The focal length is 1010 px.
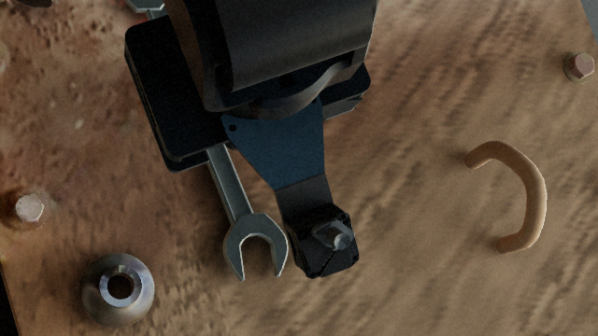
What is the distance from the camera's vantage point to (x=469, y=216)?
66.5cm

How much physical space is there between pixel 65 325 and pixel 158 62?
0.186 m

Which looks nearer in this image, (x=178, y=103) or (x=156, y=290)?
(x=178, y=103)

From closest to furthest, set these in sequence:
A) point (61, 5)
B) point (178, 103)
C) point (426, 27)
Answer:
point (178, 103) < point (61, 5) < point (426, 27)

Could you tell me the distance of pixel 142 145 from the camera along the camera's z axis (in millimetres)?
609

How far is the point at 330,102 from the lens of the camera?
1.559 feet

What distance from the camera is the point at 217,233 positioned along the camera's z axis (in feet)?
2.001

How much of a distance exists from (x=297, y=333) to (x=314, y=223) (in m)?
0.176

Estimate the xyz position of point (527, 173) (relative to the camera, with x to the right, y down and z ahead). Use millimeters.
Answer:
(138, 3, 613)

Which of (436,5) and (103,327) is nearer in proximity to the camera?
(103,327)

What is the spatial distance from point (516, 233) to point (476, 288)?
0.044m

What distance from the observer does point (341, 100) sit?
47.8 centimetres

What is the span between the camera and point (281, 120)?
466 millimetres

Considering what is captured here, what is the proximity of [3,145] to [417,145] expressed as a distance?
0.856 ft

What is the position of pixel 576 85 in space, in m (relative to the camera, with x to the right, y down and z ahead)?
(0.196, -0.058, 0.716)

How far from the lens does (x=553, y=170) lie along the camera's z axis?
0.693 meters

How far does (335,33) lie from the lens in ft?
1.247
